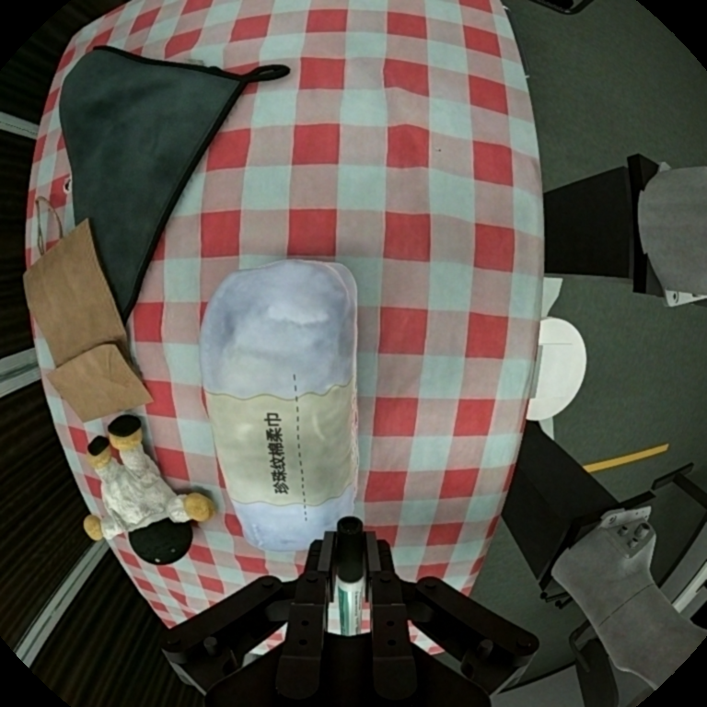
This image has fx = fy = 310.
> Gripper needs to face the marker pen seen at (x=350, y=612). What's the shift across and up/down? Tell me briefly.
Move 0 millimeters to the left and 64 millimeters down.
> How far forward must the end effector still travel before its fingertips draw even with the dark grey cloth seen at (x=156, y=138)? Tell me briefly.
74 millimeters in the pointing direction.
> depth from camera for the marker pen seen at (x=350, y=612)
Tell me briefly.
Looks like 155 millimeters.
> If I want the fingers aimed exactly at the dark grey cloth seen at (x=156, y=138), how do I shift them without going forward? Answer in a sentence.
190 millimeters to the left and 313 millimeters up should do it.
> Looking at this photo, what's the depth of the plush doll seen at (x=166, y=513)? Tell me briefly.
Depth: 286 millimeters.
> What's the planar correction from the current tool axis to the brown paper bag seen at (x=105, y=370)? Tell me briefly.
Roughly 265 millimeters to the left and 84 millimeters up.
> distance from camera to the brown paper bag seen at (x=105, y=370)? Tell me briefly.
Close to 262 millimeters.
> what's the side-to-side gap from the fingers to the plush doll seen at (x=166, y=513)
Tell me briefly.
Best guess: 217 millimeters to the left.
